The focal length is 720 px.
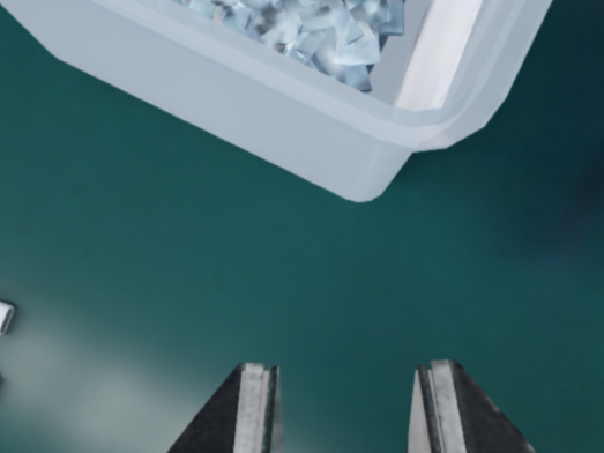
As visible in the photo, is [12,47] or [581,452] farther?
[12,47]

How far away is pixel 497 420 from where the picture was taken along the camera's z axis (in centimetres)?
10.0

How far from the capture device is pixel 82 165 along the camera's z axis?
26.3 cm

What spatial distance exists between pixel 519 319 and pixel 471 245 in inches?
1.21

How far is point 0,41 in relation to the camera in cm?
27.1

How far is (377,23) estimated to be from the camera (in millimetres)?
260

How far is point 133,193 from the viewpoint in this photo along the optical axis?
0.261 metres

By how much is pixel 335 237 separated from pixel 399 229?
23 mm

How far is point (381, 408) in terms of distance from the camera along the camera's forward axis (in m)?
0.248

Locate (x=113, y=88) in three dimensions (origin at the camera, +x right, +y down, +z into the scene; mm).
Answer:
(-68, -50, 268)

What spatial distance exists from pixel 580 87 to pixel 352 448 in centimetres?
15.5

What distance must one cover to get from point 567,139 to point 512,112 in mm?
22

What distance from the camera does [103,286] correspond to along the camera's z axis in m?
0.256

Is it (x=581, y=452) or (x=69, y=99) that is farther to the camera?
(x=69, y=99)

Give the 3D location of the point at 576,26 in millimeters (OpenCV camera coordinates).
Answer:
(103, -75, 269)

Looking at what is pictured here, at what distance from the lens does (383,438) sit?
0.246m

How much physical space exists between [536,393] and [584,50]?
5.01 inches

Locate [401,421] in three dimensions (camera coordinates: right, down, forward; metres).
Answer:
(0.034, 0.067, 0.247)

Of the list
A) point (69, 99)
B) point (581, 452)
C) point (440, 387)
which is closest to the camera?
point (440, 387)

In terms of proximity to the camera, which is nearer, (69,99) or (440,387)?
(440,387)

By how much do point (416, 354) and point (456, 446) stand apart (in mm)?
155

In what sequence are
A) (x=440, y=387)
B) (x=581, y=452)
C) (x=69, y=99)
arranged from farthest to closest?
(x=69, y=99), (x=581, y=452), (x=440, y=387)

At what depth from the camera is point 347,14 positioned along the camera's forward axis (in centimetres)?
25.3
